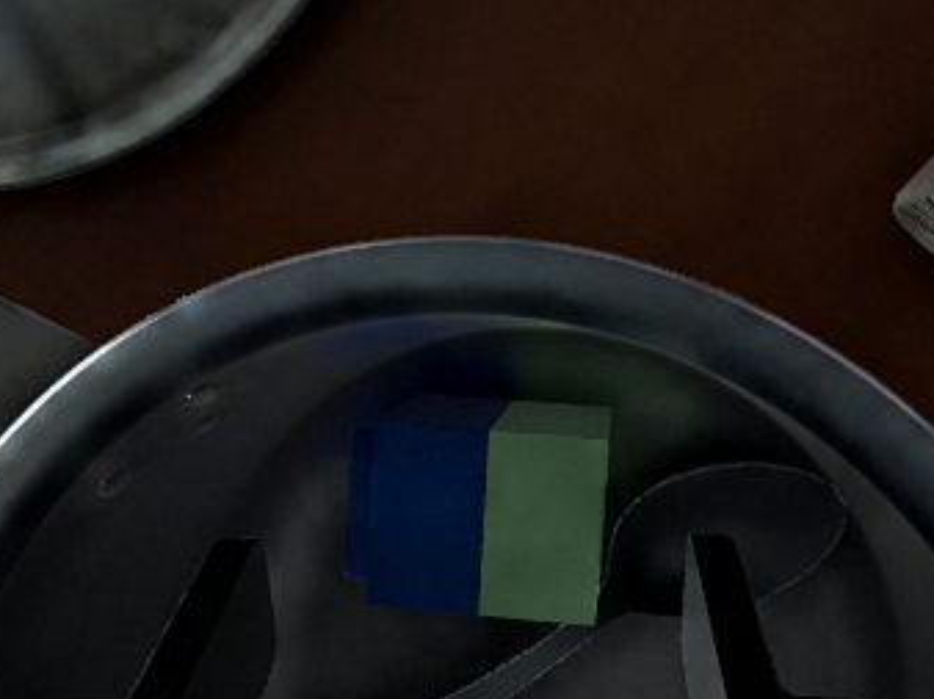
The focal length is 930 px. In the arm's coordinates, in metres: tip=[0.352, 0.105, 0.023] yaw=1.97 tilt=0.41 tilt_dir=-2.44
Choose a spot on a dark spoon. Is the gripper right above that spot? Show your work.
Dark spoon: pixel (777, 553)
Spot straight below the gripper: (501, 536)
Gap right in the image ≈ 0.048 m
Gap up in the image ≈ -0.008 m
Image right, in the arm's axes = (cos(yaw), sin(yaw)) = (cos(1.97), sin(1.97)) = (-0.389, 0.921)
Image up, in the arm's axes = (-sin(yaw), cos(yaw)) = (-0.921, -0.389)
Move = gap right · image right + gap up · image up = 0.048 · (-0.389, 0.921) + (-0.008) · (-0.921, -0.389) = (-0.011, 0.047) m
Target = tip + move = (0.352, 0.105) + (-0.011, 0.047) = (0.341, 0.152) m
Length of the move = √((-0.011)² + 0.047²) = 0.048 m
Lined up (within 0.02 m)? 0.048 ≥ 0.02, so no
